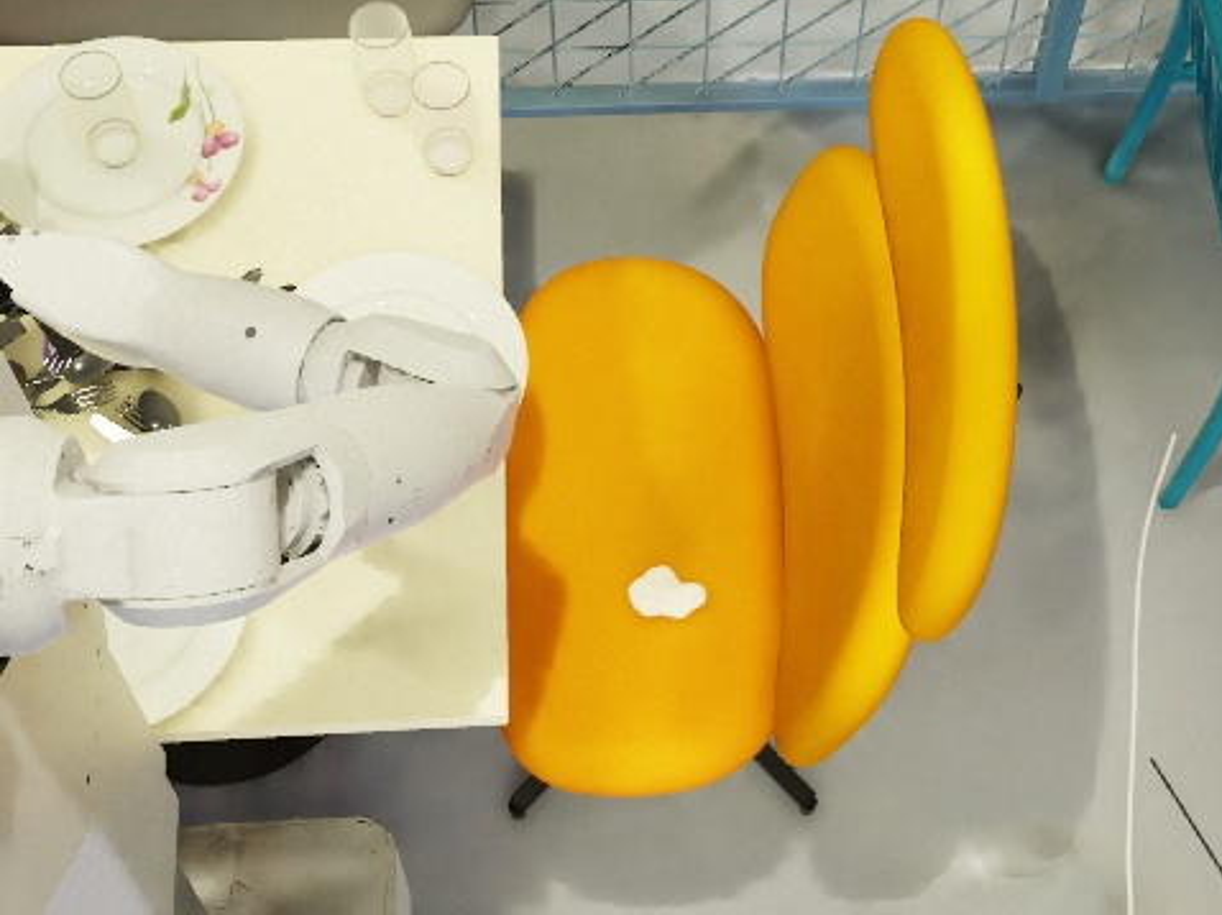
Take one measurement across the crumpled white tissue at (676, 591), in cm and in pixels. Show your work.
Physical size ≈ 8.4 cm
Endpoints: (629, 588), (705, 594)
Size in the image = √((705 - 629)² + (594 - 588)²) = 76 px
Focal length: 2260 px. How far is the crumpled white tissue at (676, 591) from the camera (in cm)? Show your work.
Distance from the camera = focal length × physical size / size in the image = 2260 × 8.4 / 76 = 249.8 cm
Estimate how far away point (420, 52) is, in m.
2.51
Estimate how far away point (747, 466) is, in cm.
259.3
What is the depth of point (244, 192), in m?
2.40
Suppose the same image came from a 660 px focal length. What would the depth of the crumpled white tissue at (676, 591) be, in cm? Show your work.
Distance from the camera = focal length × physical size / size in the image = 660 × 8.4 / 76 = 72.9 cm
